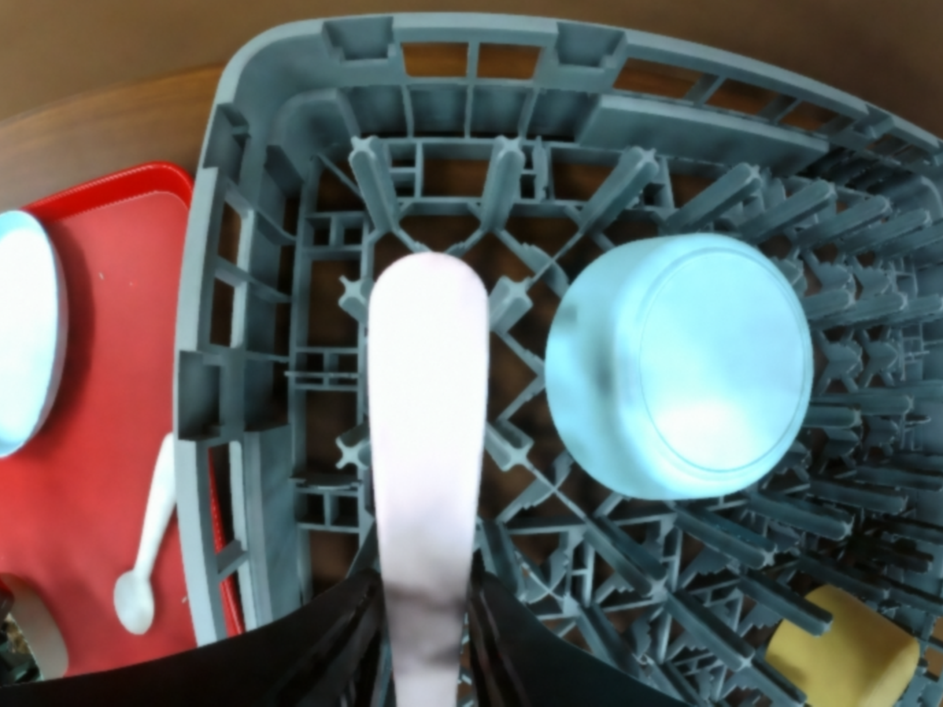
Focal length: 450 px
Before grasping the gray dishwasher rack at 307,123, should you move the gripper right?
no
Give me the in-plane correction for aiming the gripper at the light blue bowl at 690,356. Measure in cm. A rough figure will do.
9 cm to the right and 4 cm up, then it's aligned.
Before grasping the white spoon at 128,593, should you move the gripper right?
no
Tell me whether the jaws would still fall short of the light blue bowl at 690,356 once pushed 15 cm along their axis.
no
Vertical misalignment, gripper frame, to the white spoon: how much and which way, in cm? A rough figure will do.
It's 14 cm down.
